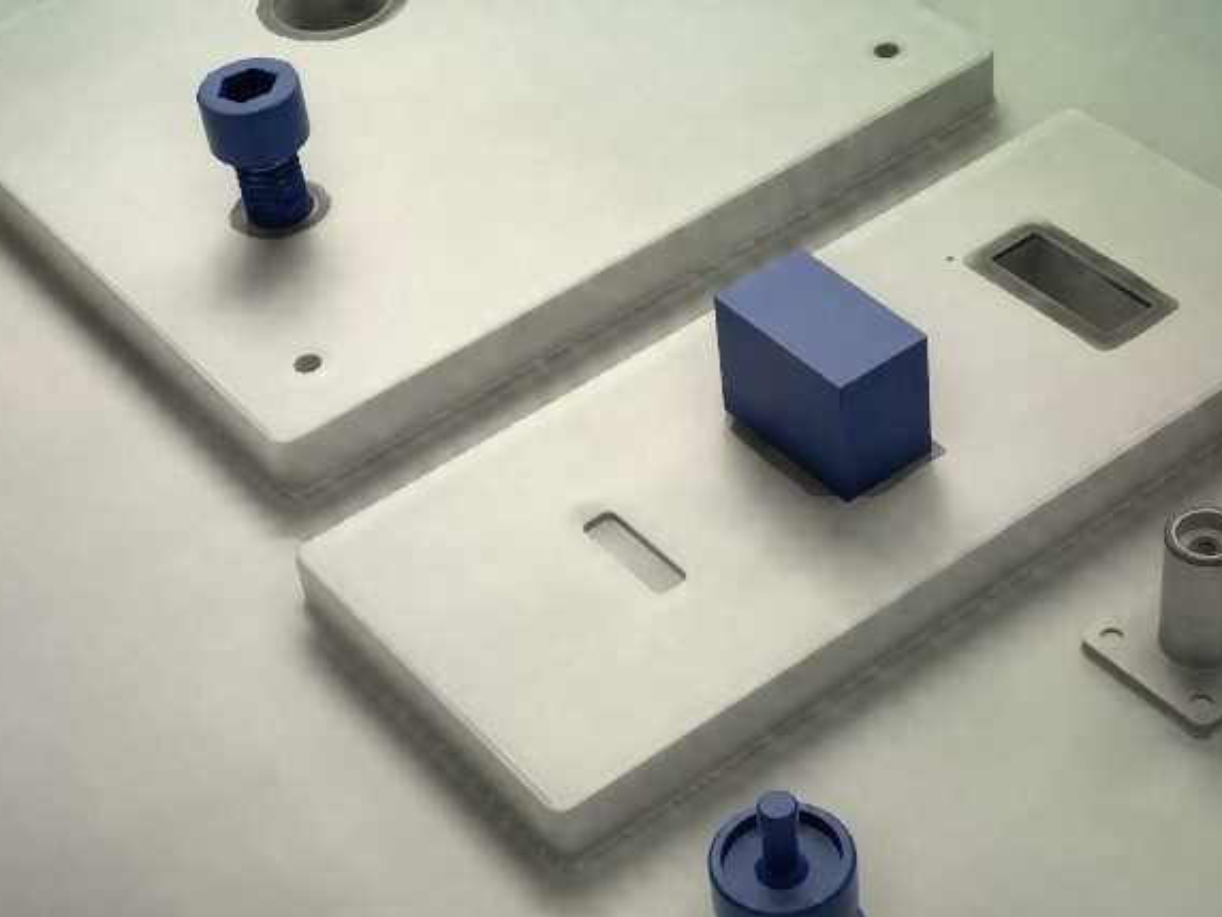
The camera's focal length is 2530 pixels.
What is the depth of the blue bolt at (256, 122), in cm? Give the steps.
Real size ~ 2.2 cm
Opposite edges: (241, 60), (283, 228)
Size in the image = sqrt((283 - 241)**2 + (228 - 60)**2) = 173 px
Depth = focal length * real size / size in the image = 2530 * 2.2 / 173 = 32.2 cm
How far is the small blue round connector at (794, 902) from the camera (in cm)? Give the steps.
Real size ~ 1.3 cm
Opposite edges: (716, 912), (858, 895)
Size in the image = sqrt((858 - 716)**2 + (912 - 895)**2) = 143 px
Depth = focal length * real size / size in the image = 2530 * 1.3 / 143 = 23.0 cm
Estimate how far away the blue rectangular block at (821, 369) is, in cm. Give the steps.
Real size ~ 2.9 cm
Opposite edges: (720, 291), (930, 452)
Size in the image = sqrt((930 - 720)**2 + (452 - 291)**2) = 265 px
Depth = focal length * real size / size in the image = 2530 * 2.9 / 265 = 27.7 cm
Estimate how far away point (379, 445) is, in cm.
29.7
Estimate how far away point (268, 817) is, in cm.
25.9
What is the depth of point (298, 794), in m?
0.26
